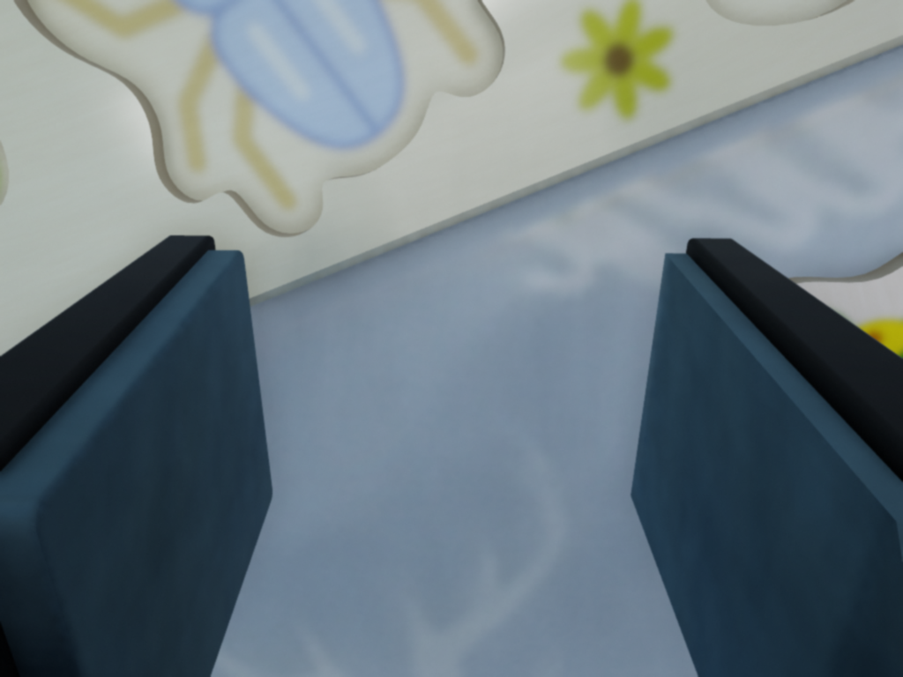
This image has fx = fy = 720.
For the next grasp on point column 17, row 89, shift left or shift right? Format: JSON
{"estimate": "left"}
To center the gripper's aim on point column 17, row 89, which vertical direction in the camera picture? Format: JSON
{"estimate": "up"}
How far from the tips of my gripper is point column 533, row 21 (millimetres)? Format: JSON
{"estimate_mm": 44}
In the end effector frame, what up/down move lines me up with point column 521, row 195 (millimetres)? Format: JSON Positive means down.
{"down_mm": -13}
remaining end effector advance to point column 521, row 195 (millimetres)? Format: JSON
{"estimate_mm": 25}
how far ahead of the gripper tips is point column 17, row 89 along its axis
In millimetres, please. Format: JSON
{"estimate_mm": 27}
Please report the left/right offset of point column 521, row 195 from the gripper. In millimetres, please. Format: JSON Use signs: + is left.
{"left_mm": -9}
